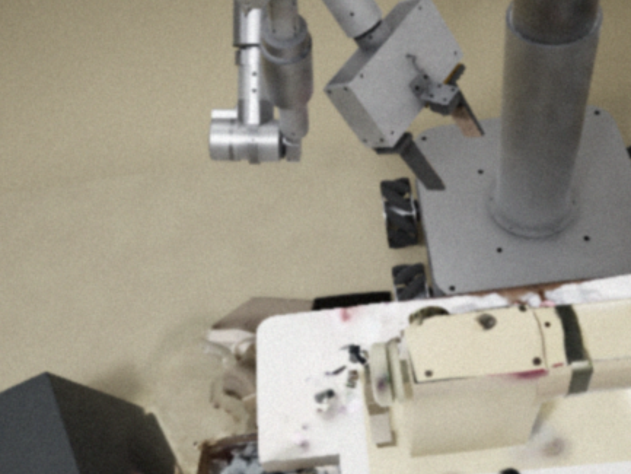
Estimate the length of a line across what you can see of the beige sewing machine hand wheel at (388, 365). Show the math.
Real size ≈ 6.8 cm
Endpoints: (385, 342), (393, 402)
Size in the image = √((393 − 385)² + (402 − 342)²) = 61 px
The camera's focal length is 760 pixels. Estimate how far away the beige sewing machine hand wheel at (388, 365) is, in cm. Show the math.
Depth = focal length × real size / size in the image = 760 × 6.8 / 61 = 84.7 cm
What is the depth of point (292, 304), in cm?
197.1
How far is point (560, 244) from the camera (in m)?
1.643
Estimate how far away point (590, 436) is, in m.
0.973
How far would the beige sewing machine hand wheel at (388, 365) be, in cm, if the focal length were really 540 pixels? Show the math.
Depth = focal length × real size / size in the image = 540 × 6.8 / 61 = 60.2 cm
